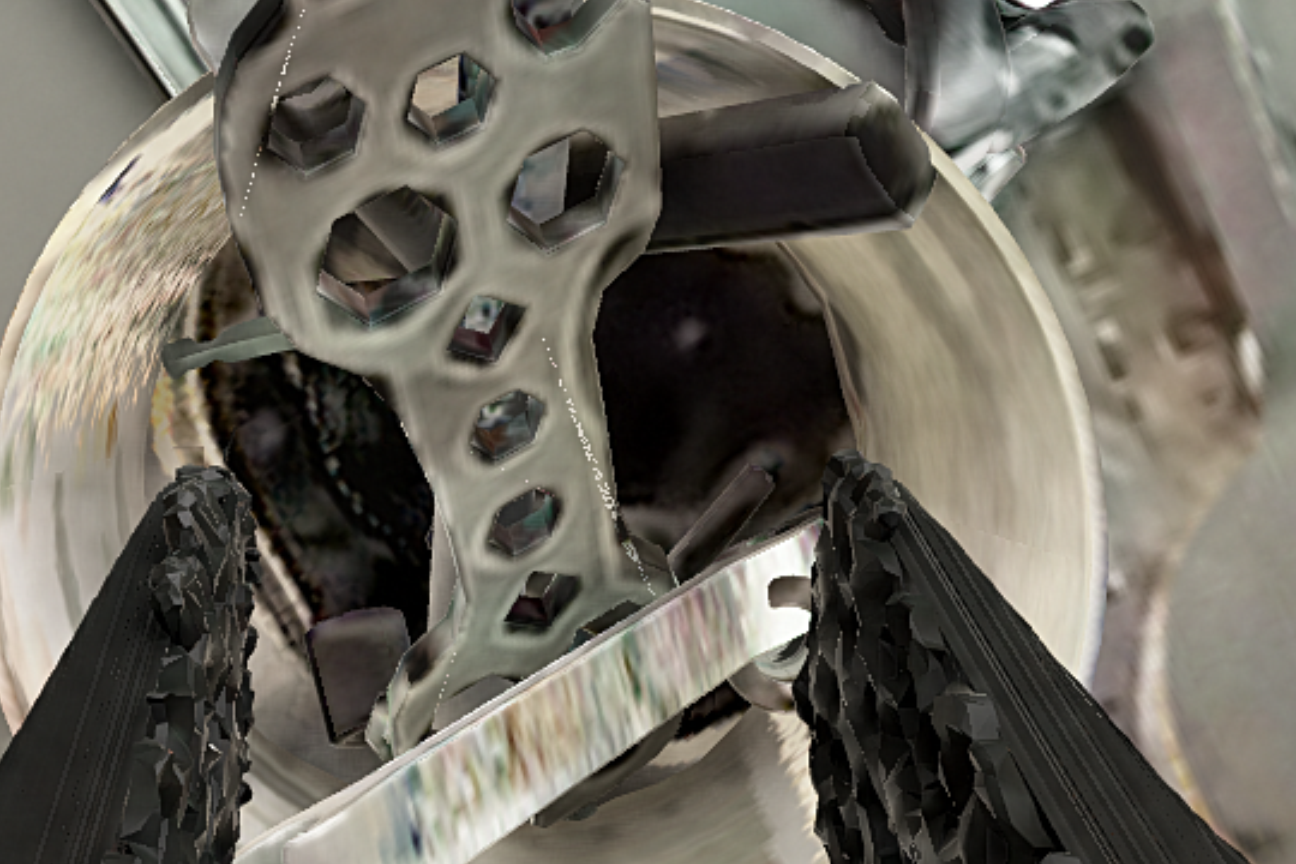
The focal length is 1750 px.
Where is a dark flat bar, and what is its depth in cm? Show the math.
Position in the image: (781, 157)
Edge pixels: (778, 96), (792, 239)
Apparent size = √((792 - 778)² + (239 - 96)²) = 144 px
Actual size ≈ 1.6 cm
Distance = focal length · actual size / apparent size = 1750 · 1.6 / 144 = 19.4 cm
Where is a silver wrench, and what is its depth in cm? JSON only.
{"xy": [462, 810], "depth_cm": 19.6}
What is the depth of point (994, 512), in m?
0.21
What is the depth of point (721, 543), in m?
0.26
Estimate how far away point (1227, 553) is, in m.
0.34
